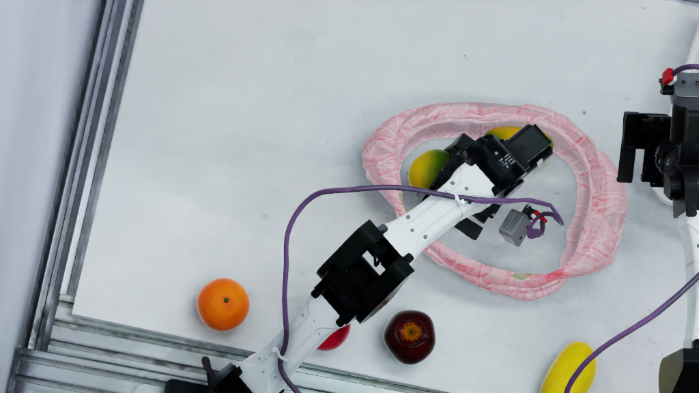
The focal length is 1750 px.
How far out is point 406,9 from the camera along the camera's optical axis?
2784 mm

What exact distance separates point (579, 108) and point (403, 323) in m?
0.476

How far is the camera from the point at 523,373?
2.645 metres

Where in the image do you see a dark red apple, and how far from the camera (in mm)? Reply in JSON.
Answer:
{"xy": [403, 344], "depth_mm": 2557}

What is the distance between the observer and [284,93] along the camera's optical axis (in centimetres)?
272.6

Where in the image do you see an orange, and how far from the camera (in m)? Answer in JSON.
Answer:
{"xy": [226, 305], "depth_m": 2.553}

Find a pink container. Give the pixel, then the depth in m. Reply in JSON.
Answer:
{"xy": [381, 154], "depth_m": 2.683}

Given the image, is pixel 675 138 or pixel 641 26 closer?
pixel 675 138

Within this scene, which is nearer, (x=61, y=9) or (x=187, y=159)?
(x=61, y=9)

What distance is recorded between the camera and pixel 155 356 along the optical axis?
261.5cm

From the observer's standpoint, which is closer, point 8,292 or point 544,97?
point 8,292

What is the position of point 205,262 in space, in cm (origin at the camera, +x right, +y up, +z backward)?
(-21.7, -9.9, -264.3)

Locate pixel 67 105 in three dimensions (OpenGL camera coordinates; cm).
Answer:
(-43.0, 13.9, -267.2)

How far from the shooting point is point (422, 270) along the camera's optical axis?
2672 mm

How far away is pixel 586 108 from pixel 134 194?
2.367ft

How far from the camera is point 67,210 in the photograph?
2703 mm

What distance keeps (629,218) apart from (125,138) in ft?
2.584

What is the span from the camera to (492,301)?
105.11 inches

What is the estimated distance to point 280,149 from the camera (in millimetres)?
2701

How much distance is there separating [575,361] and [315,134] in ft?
1.735
